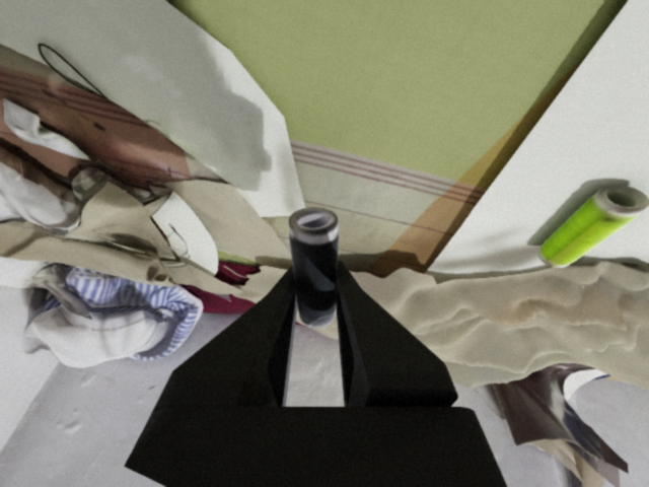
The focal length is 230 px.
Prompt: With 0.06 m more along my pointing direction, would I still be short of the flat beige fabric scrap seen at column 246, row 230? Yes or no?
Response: yes

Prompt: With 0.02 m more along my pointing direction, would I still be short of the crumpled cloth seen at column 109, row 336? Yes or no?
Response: yes

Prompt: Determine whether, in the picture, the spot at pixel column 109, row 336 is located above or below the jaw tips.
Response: below

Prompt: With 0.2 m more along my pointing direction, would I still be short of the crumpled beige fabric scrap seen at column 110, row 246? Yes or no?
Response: no

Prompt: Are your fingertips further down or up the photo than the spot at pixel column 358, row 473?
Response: up

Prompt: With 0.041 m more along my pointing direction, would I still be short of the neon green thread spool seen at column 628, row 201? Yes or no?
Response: no

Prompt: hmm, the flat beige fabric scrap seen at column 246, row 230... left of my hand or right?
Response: left

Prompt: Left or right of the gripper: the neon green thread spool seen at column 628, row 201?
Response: right

